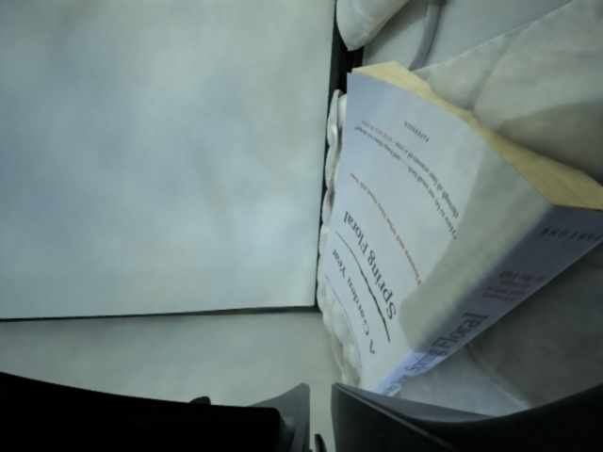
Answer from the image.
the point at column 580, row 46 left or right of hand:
Right.
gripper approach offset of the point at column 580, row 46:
0.7cm.
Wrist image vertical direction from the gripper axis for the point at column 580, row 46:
Up.
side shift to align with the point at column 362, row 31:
Right: 7.0cm.
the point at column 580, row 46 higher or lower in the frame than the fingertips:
Higher.
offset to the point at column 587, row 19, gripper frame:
Right: 7.5cm; up: 11.9cm; forward: 1.0cm.
